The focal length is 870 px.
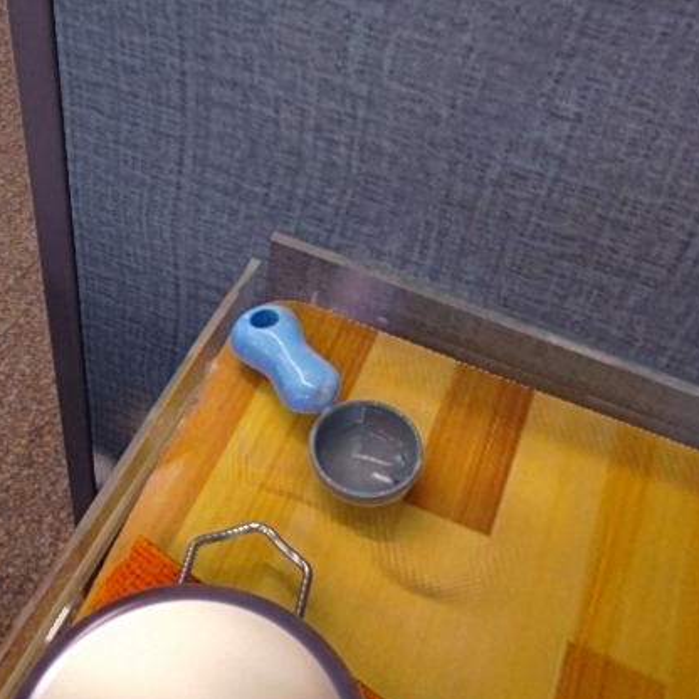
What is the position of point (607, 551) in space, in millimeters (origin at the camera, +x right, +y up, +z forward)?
(82, -64, 281)

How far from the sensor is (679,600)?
274 millimetres

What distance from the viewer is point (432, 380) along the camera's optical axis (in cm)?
31.5

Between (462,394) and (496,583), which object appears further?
(462,394)

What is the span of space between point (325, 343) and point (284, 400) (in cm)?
4.2

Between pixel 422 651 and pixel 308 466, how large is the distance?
2.71 inches

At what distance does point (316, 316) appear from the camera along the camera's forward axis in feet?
1.071

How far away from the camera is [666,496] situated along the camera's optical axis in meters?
0.299

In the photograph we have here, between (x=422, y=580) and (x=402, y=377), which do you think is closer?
(x=422, y=580)

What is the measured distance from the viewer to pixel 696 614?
0.894 ft

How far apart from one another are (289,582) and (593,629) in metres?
0.092

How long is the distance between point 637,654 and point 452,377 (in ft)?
0.358

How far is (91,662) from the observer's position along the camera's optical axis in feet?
0.643

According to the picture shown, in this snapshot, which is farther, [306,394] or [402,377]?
[402,377]

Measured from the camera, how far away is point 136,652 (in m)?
0.199

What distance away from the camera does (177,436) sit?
28.4 cm

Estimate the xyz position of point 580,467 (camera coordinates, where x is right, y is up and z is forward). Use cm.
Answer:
(7.8, -4.0, 30.1)
